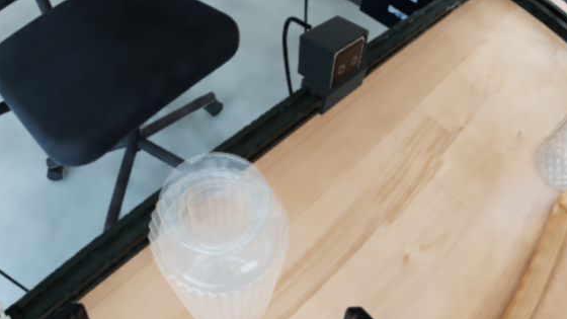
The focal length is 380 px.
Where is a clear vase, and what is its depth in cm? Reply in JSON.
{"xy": [218, 262], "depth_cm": 12.7}
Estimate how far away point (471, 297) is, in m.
0.232
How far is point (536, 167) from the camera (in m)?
0.287
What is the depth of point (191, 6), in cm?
76.3
